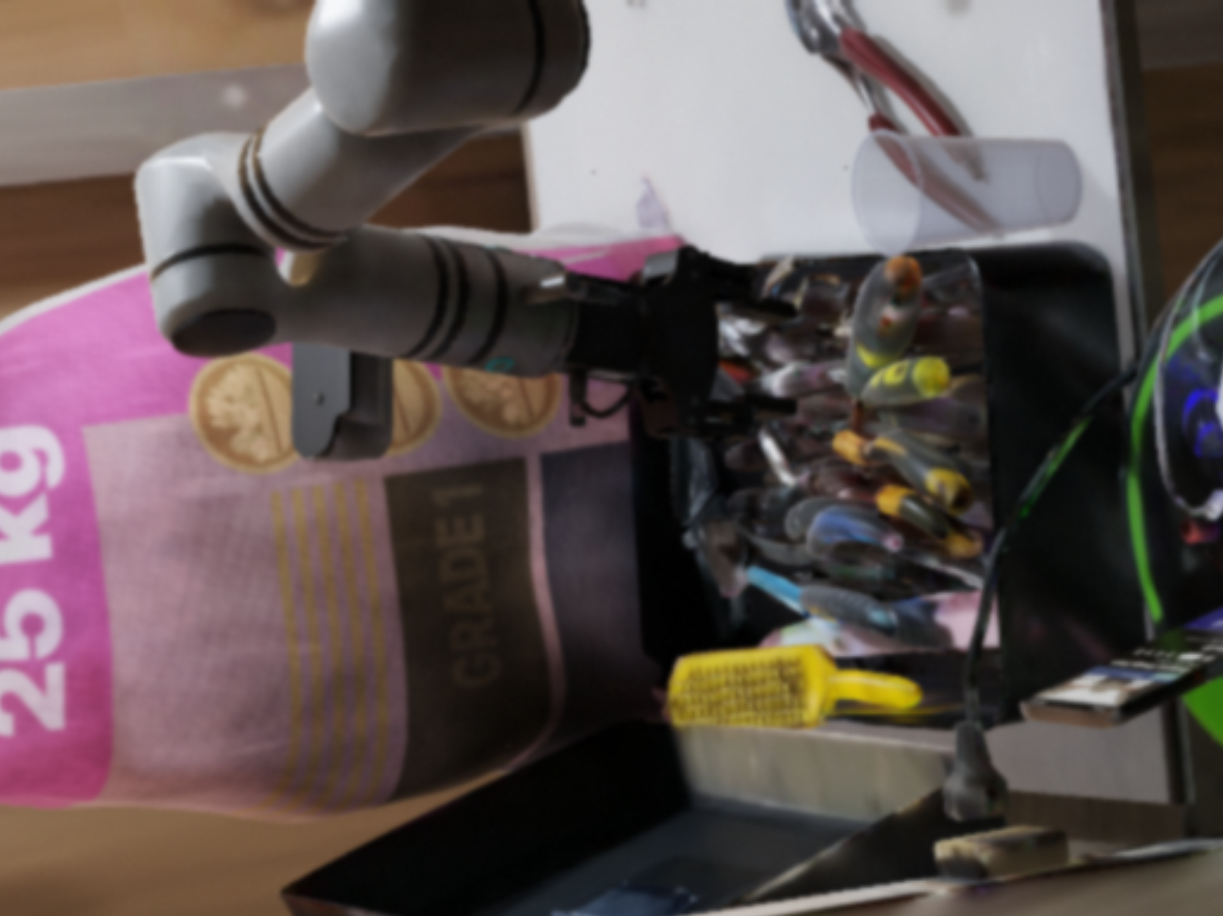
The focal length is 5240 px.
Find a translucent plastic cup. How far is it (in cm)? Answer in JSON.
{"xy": [902, 217], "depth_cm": 259.0}
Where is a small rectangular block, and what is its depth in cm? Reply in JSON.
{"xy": [1021, 845], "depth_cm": 248.4}
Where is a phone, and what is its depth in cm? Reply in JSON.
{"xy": [1186, 645], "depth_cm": 240.1}
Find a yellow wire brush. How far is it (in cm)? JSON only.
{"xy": [798, 686], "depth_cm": 270.2}
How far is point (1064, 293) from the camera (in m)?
2.551
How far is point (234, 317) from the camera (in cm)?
225.6
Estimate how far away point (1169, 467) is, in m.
2.503
